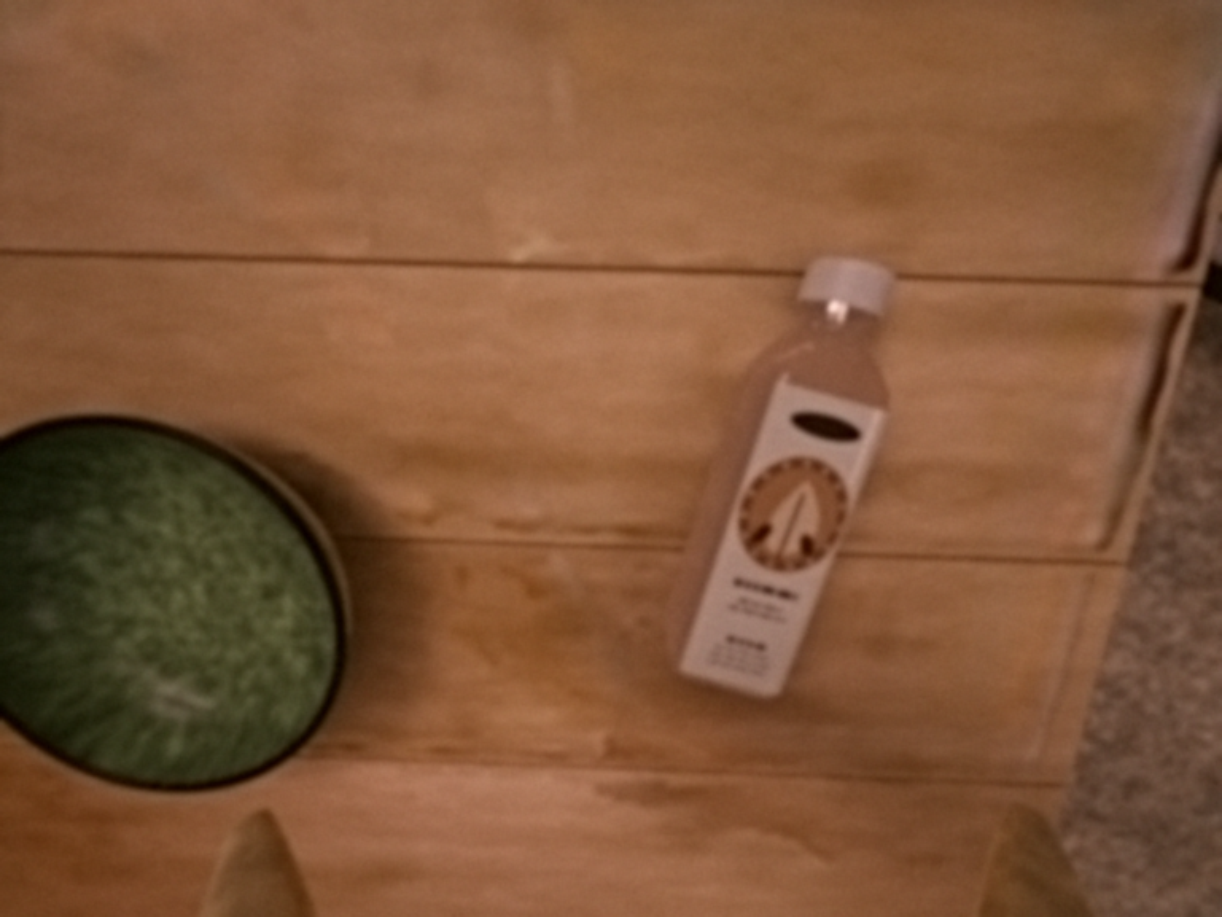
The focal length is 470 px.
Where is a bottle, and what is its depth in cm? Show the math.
Location: (823, 400)
Opposite edges: (718, 687), (845, 304)
Size in pixels = √((845 - 718)² + (687 - 304)²) = 404 px
True size ≈ 18.3 cm
Distance from the camera = focal length × true size / size in pixels = 470 × 18.3 / 404 = 21.3 cm
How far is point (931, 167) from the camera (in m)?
0.227
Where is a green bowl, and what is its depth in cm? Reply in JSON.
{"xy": [137, 600], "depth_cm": 27.1}
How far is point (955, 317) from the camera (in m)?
0.241
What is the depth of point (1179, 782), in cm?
82.2
